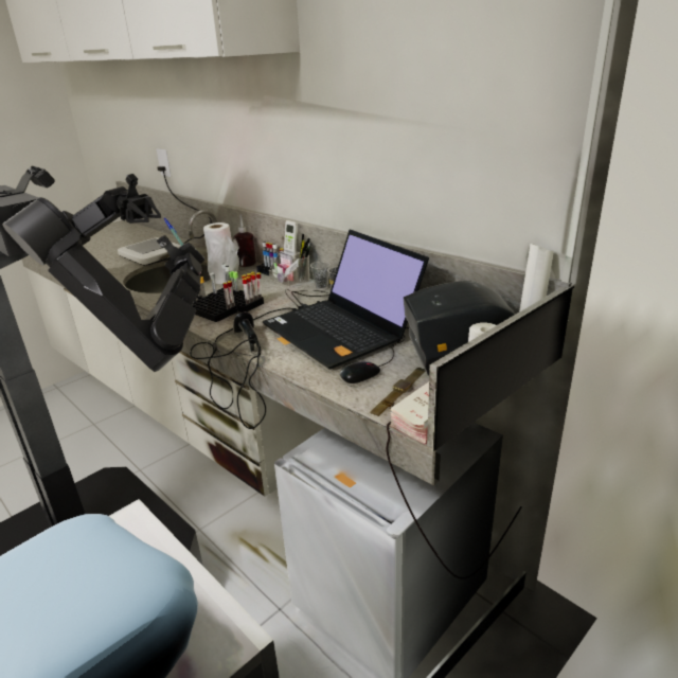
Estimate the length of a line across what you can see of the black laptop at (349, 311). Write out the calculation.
Physical size ≈ 41.7 cm
Edges: (308, 355), (408, 250)
Apparent size = √((408 − 308)² + (355 − 250)²) = 145 px
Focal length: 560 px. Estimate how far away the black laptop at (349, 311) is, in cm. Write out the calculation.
Depth = focal length × physical size ÷ apparent size = 560 × 41.7 ÷ 145 = 161.0 cm
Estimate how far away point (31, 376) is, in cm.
151.9
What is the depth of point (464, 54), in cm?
139.0
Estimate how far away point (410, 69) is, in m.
1.505
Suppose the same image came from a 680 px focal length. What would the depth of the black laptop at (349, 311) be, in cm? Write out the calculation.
Depth = focal length × physical size ÷ apparent size = 680 × 41.7 ÷ 145 = 195.6 cm
